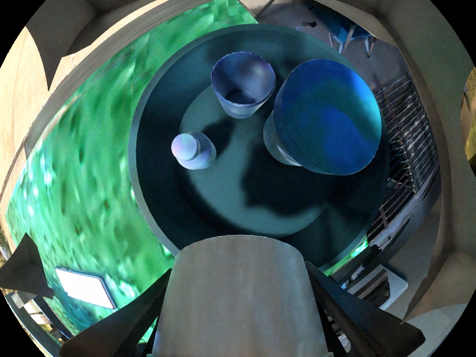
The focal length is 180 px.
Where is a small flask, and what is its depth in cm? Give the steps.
Position in the image: (201, 149)
Opposite edges: (190, 132), (197, 169)
Apparent span = √((197 - 190)² + (169 - 132)²) = 38 px
Real span ≈ 3.4 cm
Depth = focal length × real span / apparent span = 180 × 3.4 / 38 = 16.1 cm
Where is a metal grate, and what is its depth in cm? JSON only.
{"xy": [413, 178], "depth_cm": 84.1}
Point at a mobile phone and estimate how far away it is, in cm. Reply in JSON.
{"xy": [79, 281], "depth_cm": 20.7}
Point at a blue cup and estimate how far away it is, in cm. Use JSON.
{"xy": [236, 77], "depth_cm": 17.6}
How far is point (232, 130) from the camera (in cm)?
20.8
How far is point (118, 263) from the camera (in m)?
0.217
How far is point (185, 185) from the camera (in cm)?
21.0
